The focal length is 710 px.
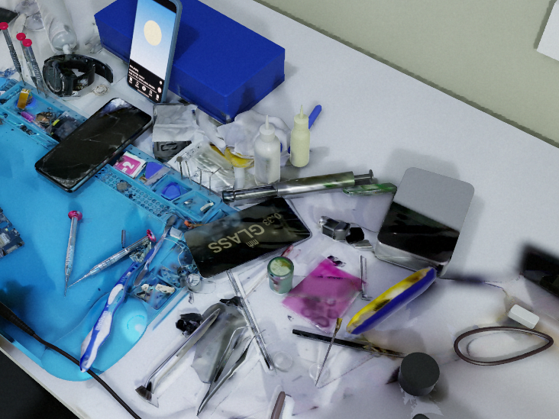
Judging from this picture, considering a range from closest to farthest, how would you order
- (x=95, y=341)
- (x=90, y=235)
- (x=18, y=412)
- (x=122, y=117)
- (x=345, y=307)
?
1. (x=95, y=341)
2. (x=345, y=307)
3. (x=90, y=235)
4. (x=122, y=117)
5. (x=18, y=412)

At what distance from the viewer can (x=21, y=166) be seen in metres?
0.969

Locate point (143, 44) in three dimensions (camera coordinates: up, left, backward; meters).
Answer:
(0.236, 0.195, -1.017)

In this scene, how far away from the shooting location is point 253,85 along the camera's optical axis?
101.0 centimetres

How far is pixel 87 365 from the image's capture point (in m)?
0.765

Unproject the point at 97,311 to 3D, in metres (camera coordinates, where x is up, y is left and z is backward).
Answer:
(-0.118, 0.211, -0.819)

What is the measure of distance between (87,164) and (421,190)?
1.446 feet

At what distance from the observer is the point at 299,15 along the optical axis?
3.923 feet

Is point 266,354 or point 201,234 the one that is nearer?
point 266,354

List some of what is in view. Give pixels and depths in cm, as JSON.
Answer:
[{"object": "lit phone", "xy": [165, 24], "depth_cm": 97.7}, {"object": "black cracked phone", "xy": [69, 172], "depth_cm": 94.0}, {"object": "black cylinder", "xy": [413, 375], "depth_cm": 76.6}, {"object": "black glass card", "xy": [279, 229], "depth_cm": 90.6}]

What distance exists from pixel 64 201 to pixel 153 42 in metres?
0.259

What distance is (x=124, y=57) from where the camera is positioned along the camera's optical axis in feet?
3.588

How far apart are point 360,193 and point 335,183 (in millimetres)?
35

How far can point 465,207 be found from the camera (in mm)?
895

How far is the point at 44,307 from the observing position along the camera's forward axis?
83.8 cm

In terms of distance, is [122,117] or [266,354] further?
[122,117]

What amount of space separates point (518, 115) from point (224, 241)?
480mm

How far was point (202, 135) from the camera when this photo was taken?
0.988 m
